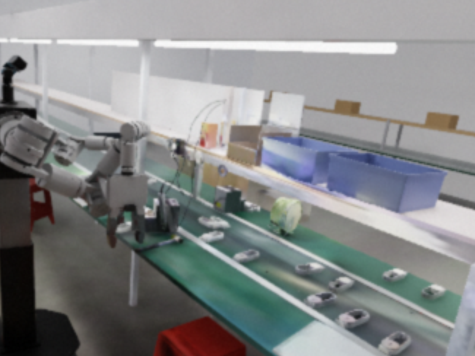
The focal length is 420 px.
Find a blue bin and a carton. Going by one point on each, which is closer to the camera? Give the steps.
Blue bin: pixel (390, 175), depth ≈ 138.0 cm
Carton: pixel (243, 149), depth ≈ 193.7 cm
Comparison: 138.0 < 193.7
Closer to the camera: blue bin
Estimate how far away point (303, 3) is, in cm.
120.7
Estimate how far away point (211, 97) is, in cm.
239.6
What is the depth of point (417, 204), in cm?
143.0
